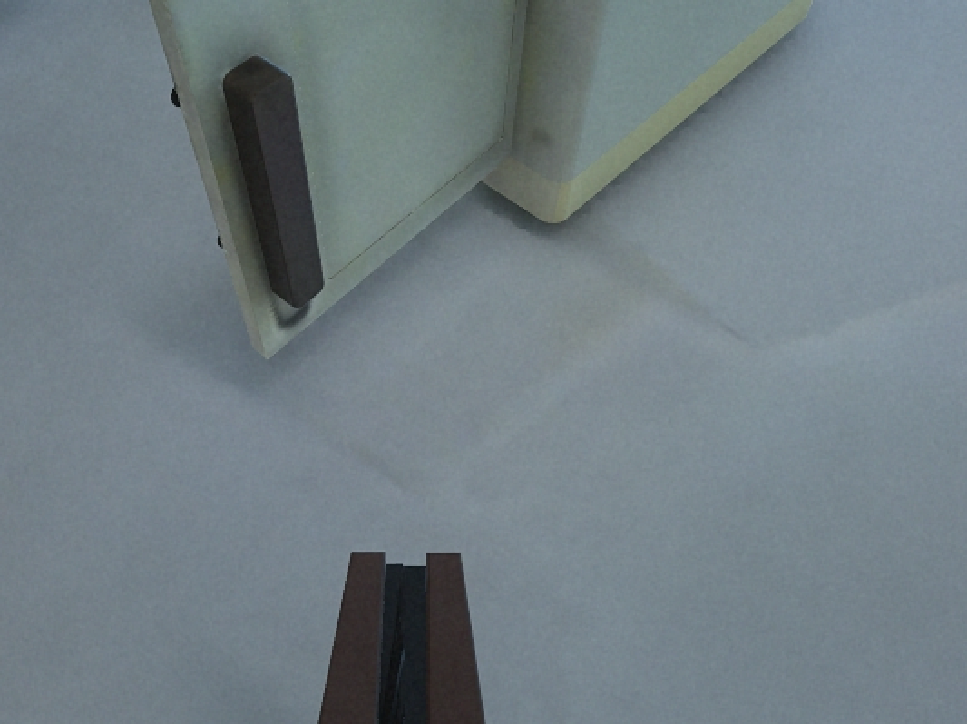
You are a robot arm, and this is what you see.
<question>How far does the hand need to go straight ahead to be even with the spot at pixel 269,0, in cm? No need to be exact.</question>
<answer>About 12 centimetres.</answer>
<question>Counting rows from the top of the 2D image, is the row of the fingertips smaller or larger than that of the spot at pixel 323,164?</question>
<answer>The row number is larger for the fingertips.</answer>
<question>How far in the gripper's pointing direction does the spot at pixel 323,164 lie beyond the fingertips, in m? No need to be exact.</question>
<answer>Still 0.15 metres.</answer>
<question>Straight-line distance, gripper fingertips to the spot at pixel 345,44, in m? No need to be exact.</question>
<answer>0.15 metres away.</answer>
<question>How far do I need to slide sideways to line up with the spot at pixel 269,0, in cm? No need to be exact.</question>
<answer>About 3 centimetres left, I think.</answer>
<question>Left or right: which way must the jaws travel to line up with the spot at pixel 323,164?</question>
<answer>It's left for the spot at pixel 323,164.</answer>
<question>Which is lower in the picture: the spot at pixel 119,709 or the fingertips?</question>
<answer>The spot at pixel 119,709 is lower in the picture.</answer>
